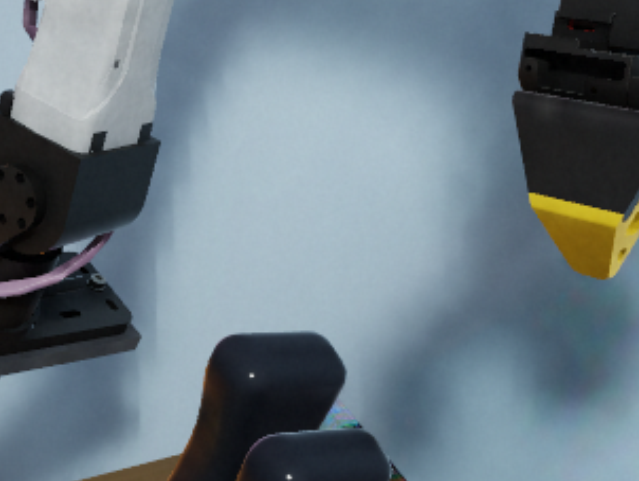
Input: Need to know the nearer one: the point at [314, 344] or the point at [553, 96].
Output: The point at [314, 344]
Input: Depth-wise, the point at [570, 51] or the point at [117, 166]: which comes first?
Output: The point at [570, 51]
Input: how far away is the point at [525, 75] from the camera in this shot
Output: ~41.2 cm
Input: How far away does the point at [568, 255] sit from the point where this was shot?
Output: ~42.2 cm
Input: Please tell me the depth of the point at [331, 376] as seen from the camera.
Output: ~26.4 cm
